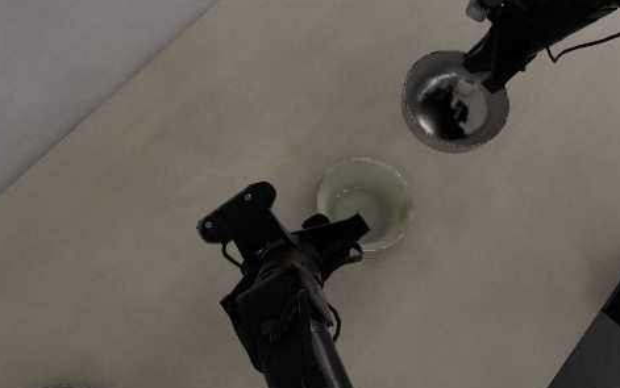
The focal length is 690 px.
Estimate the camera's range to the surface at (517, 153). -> roughly 101.0 cm
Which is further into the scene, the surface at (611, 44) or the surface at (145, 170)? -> the surface at (611, 44)
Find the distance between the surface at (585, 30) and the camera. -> roughly 109.6 cm
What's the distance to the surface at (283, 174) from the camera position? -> roughly 95.6 cm
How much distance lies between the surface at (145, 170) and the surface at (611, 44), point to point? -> roughly 74.1 cm
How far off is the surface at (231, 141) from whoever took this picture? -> roughly 96.3 cm
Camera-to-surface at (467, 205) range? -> roughly 97.3 cm
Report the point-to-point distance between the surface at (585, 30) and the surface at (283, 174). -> roughly 54.0 cm
